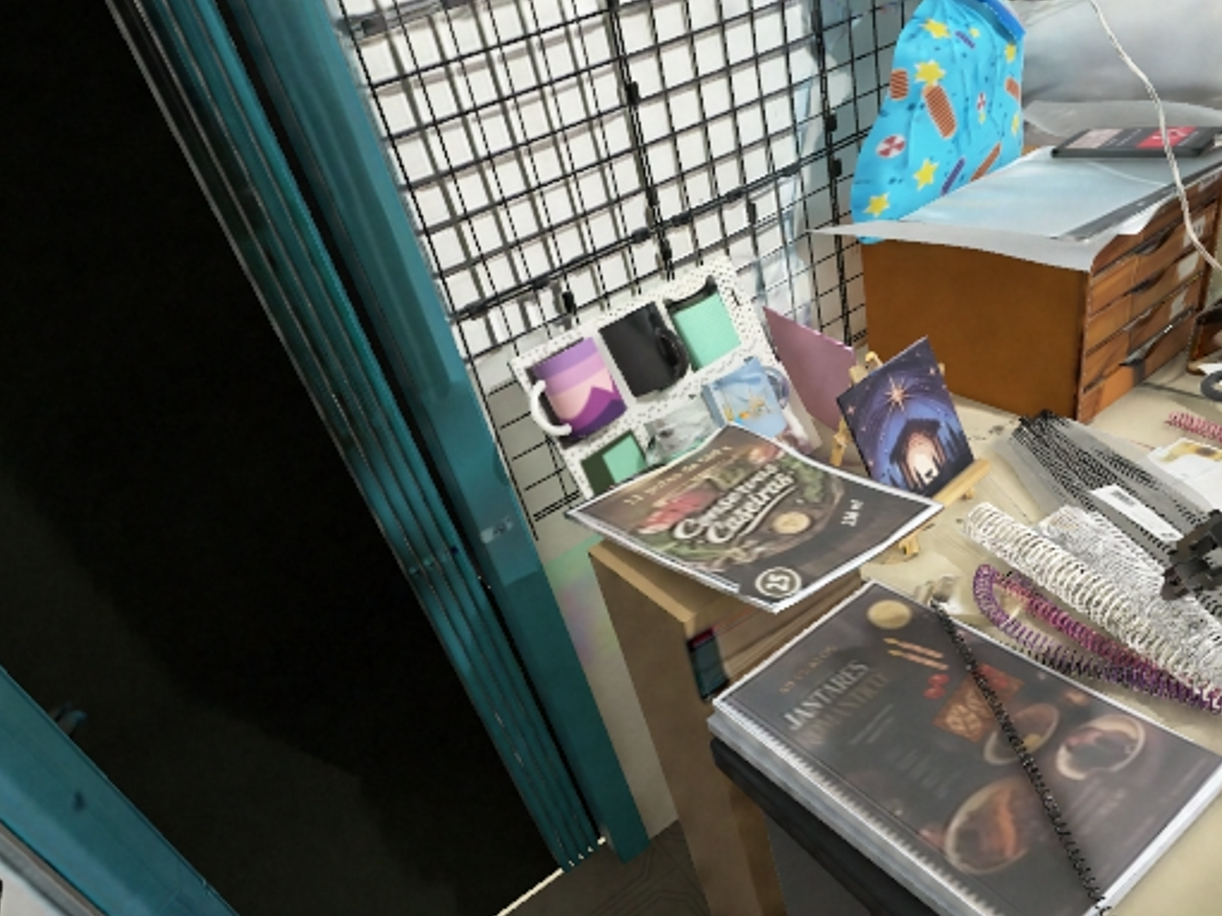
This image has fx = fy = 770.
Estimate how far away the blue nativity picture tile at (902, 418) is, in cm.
84.2
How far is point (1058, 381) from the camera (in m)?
0.892
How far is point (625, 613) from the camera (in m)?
0.767
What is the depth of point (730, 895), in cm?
98.6
